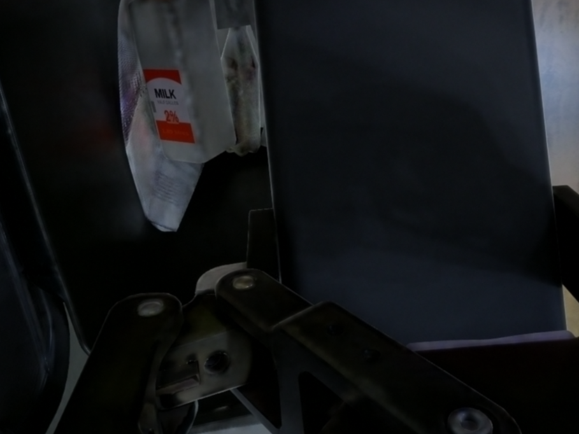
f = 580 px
Q: So how far is point x=507, y=42 from the milk jug at x=189, y=56, in meters?
A: 0.647 metres
Q: Estimate depth: the milk jug at x=189, y=56. Answer in meters.
A: 0.747 metres
Q: Is the distance from the camera to point x=228, y=86 smaller than the distance from the camera to point x=164, y=406? Reply YES or NO.
A: NO
Q: what is distance of point x=64, y=319 to the camera
Answer in meters.
A: 0.589 metres
Q: Now find how far point x=228, y=86 is from point x=276, y=55. Answer in meters.
A: 0.794 metres
